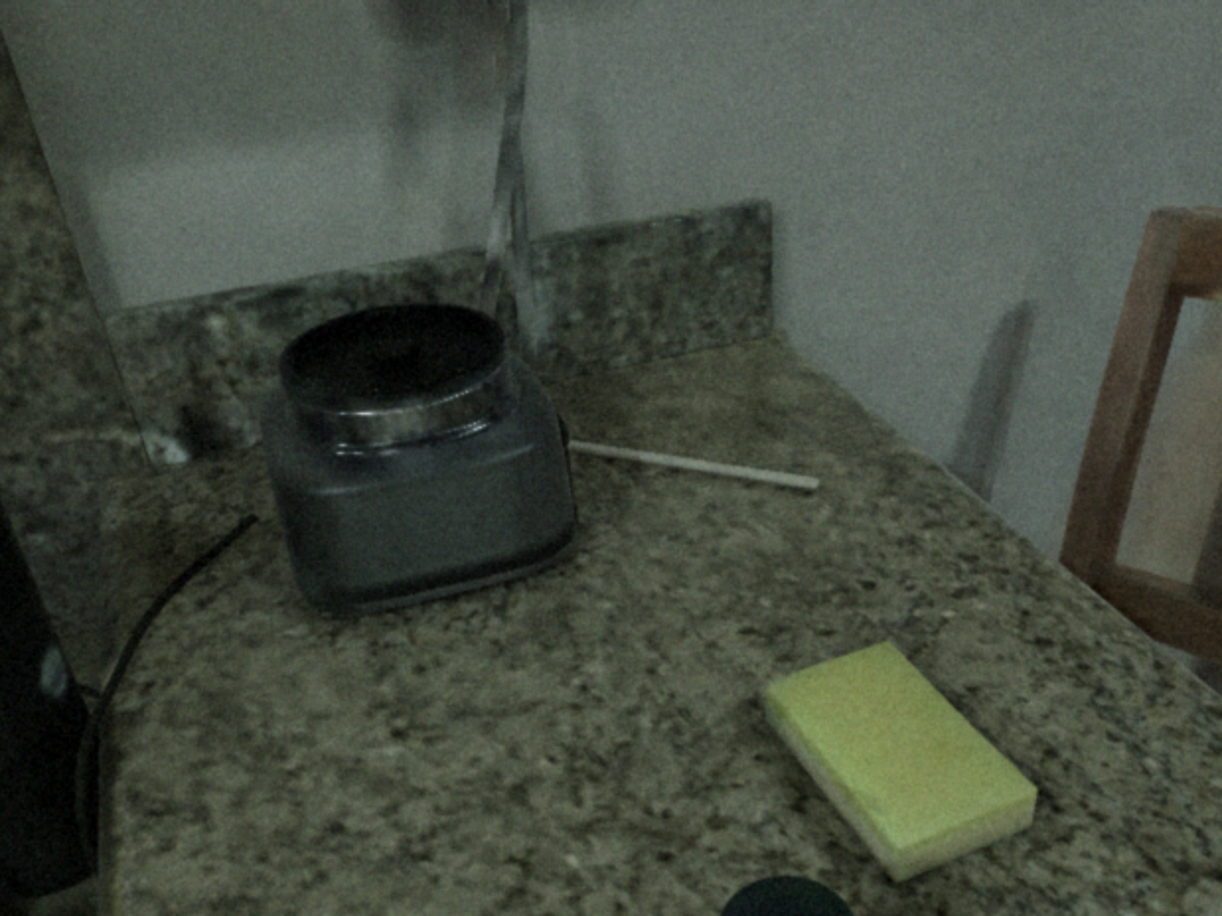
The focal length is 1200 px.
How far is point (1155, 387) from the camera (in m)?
0.981
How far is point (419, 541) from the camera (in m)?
0.630
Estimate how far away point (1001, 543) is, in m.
0.677
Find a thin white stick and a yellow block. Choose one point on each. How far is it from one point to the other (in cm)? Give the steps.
Thin white stick: at (628, 455), depth ≈ 77.4 cm
Yellow block: at (845, 743), depth ≈ 51.8 cm
Offset across the image ≈ 18.2 cm
Depth offset = 77.4 - 51.8 = 25.6 cm
Distance = √(offset across the image² + depth offset²) = √(18.2² + 25.6²) = 31.4 cm
